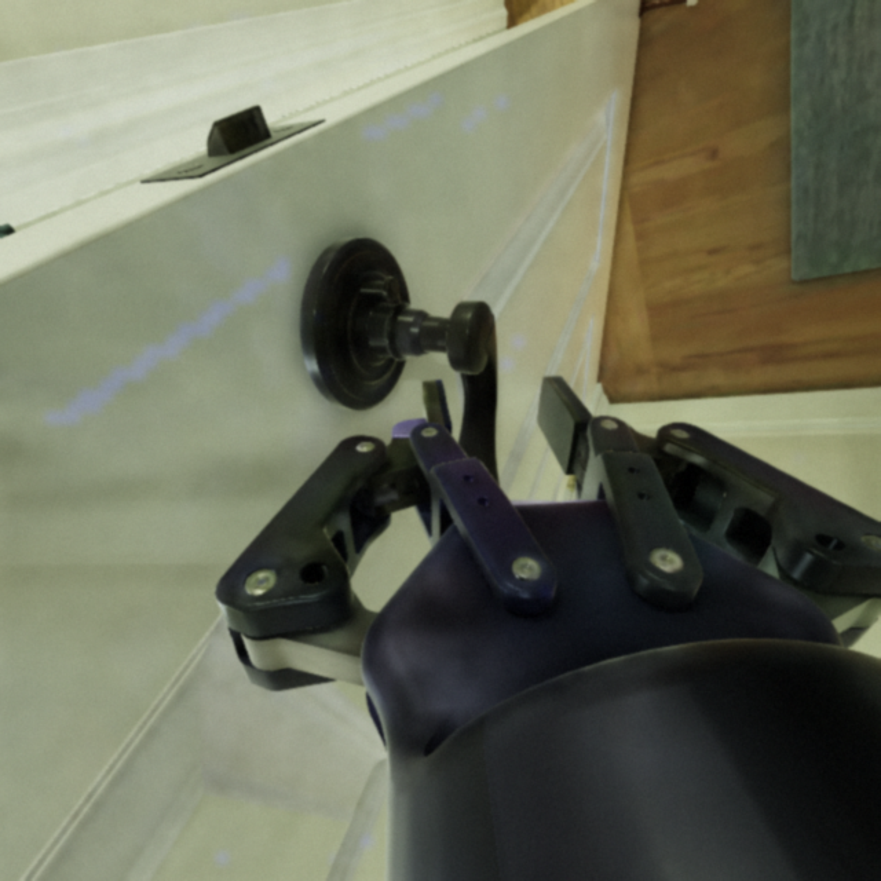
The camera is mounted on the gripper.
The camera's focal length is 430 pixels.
In this image, how far are the gripper's fingertips from the point at (40, 95)? Use inches. That's about 12.4 in.
In this image, how far are the gripper's fingertips from the point at (80, 142)? Use inches. That's about 12.2 in.
In this image, how far are the gripper's fingertips from the point at (240, 43)? Use inches. That's about 15.4 in.
